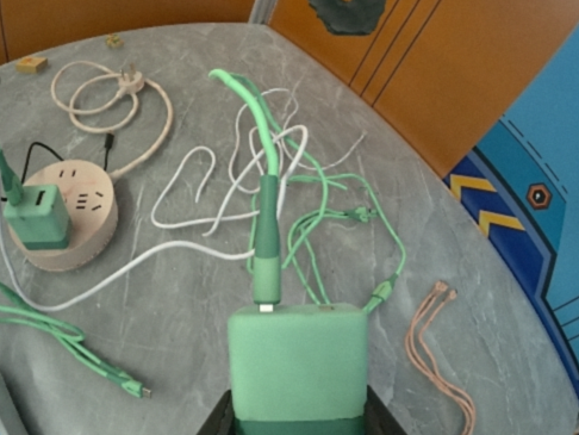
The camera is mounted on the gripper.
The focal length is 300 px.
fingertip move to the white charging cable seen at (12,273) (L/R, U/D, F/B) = Left: 16.4 cm; up: 2.5 cm; forward: 4.1 cm
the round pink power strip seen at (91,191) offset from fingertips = Left: 16.7 cm; up: 4.4 cm; forward: 14.4 cm
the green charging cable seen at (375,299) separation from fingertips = 18.5 cm
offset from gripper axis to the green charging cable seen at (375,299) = Right: 7.5 cm; down: 6.6 cm
